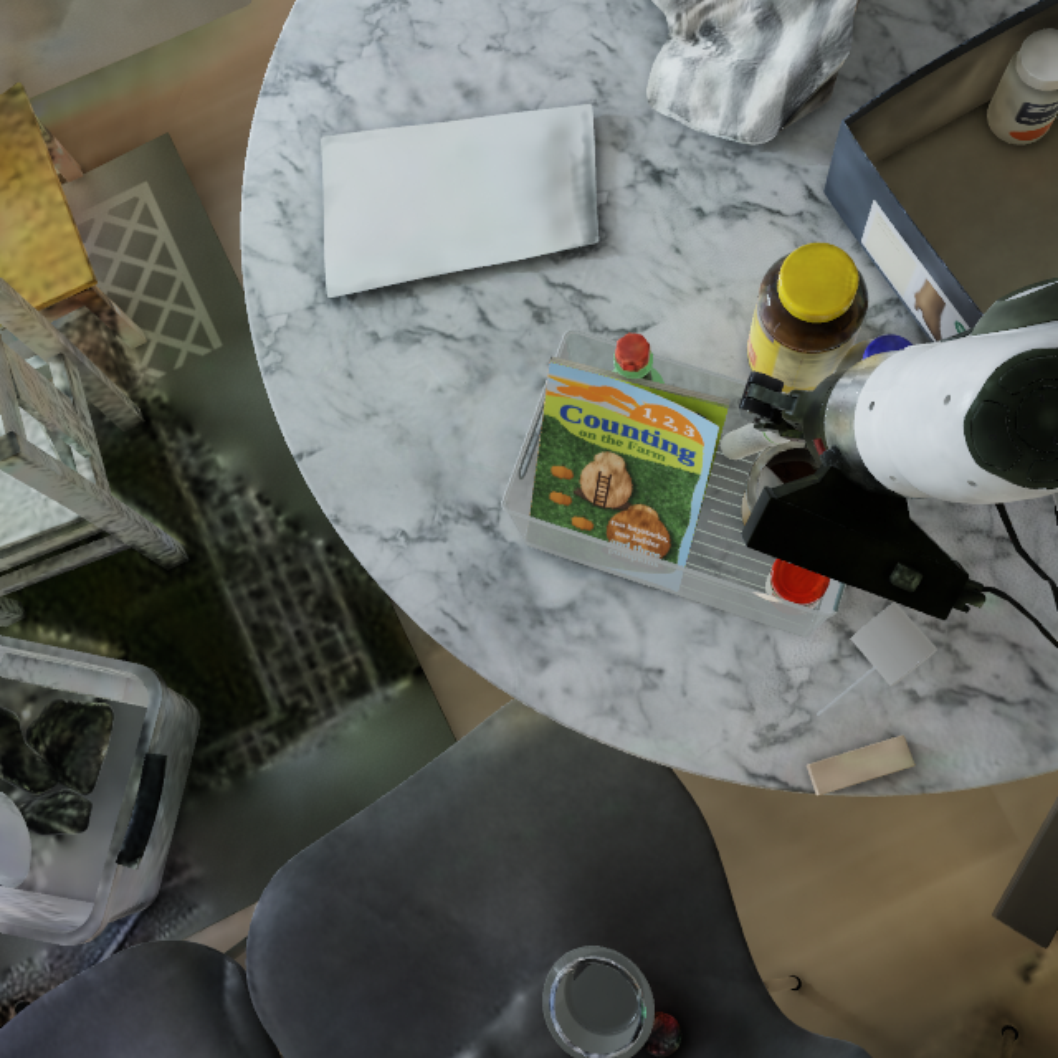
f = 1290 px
How long is the white folded sheet at (491,171) physically?
=> Maybe 0.240 meters.
How far into the scene is the white folded sheet at (491,171), counting from the camera?
=> Estimated at 1.127 meters.
